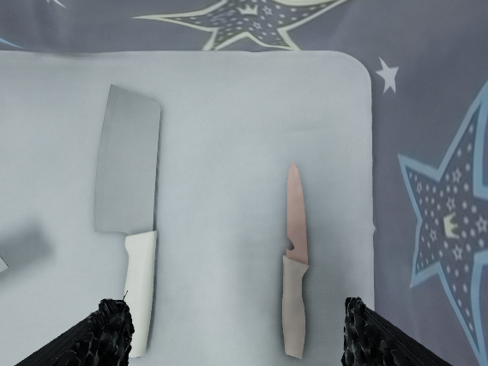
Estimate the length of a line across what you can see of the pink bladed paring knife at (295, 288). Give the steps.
Physical size ≈ 19.4 cm
Opposite edges: (294, 356), (298, 169)
Apparent size = √((298 − 294)² + (356 − 169)²) = 187 px
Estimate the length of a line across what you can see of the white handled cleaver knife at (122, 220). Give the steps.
Physical size ≈ 6.3 cm
Opposite edges: (94, 220), (153, 222)
Apparent size = √((153 − 94)² + (222 − 220)²) = 59 px
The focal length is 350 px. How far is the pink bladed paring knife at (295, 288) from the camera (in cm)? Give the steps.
Depth = focal length × physical size / apparent size = 350 × 19.4 / 187 = 36.3 cm
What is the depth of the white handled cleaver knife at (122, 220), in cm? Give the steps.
Depth = focal length × physical size / apparent size = 350 × 6.3 / 59 = 37.4 cm
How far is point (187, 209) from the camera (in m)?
0.379
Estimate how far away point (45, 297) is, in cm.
37.3
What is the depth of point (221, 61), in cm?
38.4
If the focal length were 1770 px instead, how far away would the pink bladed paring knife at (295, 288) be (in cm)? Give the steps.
Depth = focal length × physical size / apparent size = 1770 × 19.4 / 187 = 183.6 cm
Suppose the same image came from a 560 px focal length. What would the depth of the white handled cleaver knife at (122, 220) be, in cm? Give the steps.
Depth = focal length × physical size / apparent size = 560 × 6.3 / 59 = 59.8 cm
